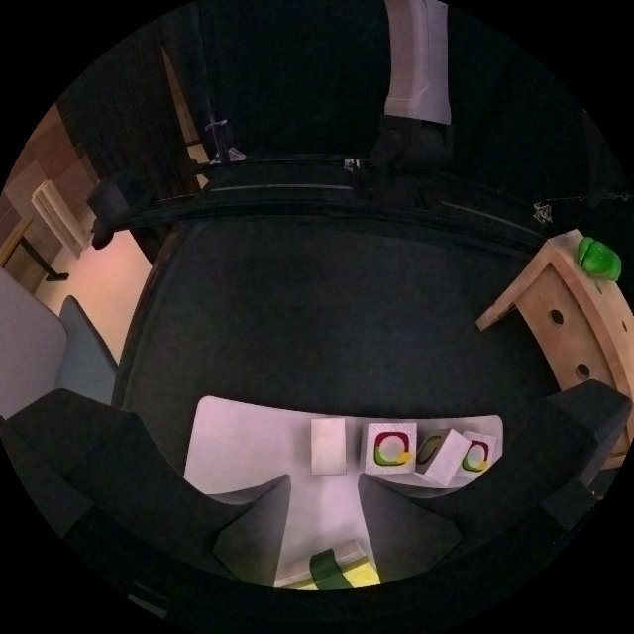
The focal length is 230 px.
**Is it the spot at (172, 153) or the spot at (494, 376) that's closer to the camera? Answer in a sentence.**
In the depth comparison of the spot at (172, 153) and the spot at (494, 376), the closer one is the spot at (494, 376).

**Depth of the spot at (320, 133) minus depth of the spot at (132, 410)? Measure in inches. Answer in a sentence.**
The camera's distance to the spot at (320, 133) is greater than its distance to the spot at (132, 410) by 7.0 inches.

**Which is farther away in this picture, the spot at (176, 360) or the spot at (453, 111)? Answer in a sentence.**
Between the spot at (176, 360) and the spot at (453, 111), the greater distance from the camera belongs to the spot at (453, 111).

**Tell me if the spot at (113, 187) is beyond 4 inches from the camera. (yes/no)**
Yes

**distance the spot at (320, 133) and the spot at (132, 410)
Measure in inches. Answer in a sentence.**
The straight-line distance between the spot at (320, 133) and the spot at (132, 410) is 20.2 inches.

